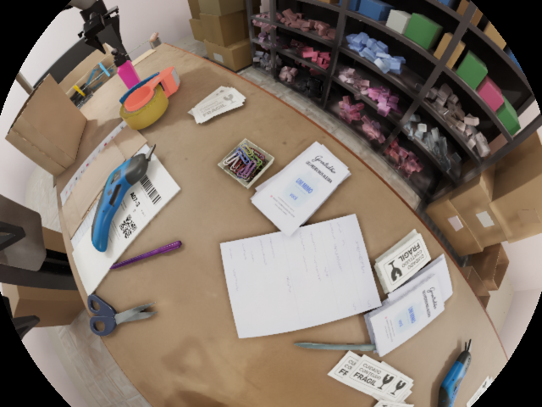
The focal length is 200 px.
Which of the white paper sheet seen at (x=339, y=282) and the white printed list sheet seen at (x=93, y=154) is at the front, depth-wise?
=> white paper sheet
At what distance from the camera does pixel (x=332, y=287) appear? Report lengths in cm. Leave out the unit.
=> 24.7
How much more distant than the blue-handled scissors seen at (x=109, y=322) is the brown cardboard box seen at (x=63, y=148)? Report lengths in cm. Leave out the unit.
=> 7.7
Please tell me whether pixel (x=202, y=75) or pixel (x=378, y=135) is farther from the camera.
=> pixel (x=378, y=135)
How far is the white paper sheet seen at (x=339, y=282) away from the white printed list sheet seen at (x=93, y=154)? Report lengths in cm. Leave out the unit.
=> 60.4
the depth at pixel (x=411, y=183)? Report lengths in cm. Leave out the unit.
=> 129.0
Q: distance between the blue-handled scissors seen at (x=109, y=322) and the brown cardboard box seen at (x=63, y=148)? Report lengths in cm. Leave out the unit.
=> 44.9
